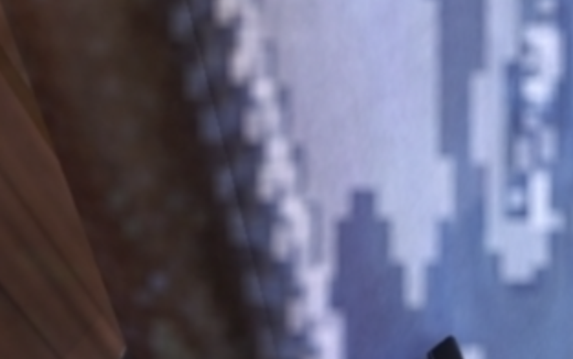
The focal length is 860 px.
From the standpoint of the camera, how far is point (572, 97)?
217 mm

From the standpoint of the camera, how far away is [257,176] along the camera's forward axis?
0.12 m

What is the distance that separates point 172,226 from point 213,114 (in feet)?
0.06

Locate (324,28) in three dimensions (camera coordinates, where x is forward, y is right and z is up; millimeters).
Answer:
(121, 5, 21)

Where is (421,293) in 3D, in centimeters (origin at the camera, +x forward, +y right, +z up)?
(15.7, 2.5, -2.1)

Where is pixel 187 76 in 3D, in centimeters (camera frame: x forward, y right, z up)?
(10.8, -1.2, 1.3)

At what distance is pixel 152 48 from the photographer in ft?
0.35

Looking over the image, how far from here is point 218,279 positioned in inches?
4.84

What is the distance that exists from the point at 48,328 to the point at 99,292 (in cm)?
5.9

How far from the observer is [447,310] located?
167 mm

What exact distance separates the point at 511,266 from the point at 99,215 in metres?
0.11

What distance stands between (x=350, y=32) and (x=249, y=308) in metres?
0.04

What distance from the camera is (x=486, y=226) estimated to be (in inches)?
7.01

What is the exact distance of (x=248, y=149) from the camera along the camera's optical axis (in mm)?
114

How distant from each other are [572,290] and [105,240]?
15.3 cm

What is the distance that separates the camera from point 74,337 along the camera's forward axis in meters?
0.75

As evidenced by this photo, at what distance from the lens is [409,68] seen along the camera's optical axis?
14.0 centimetres
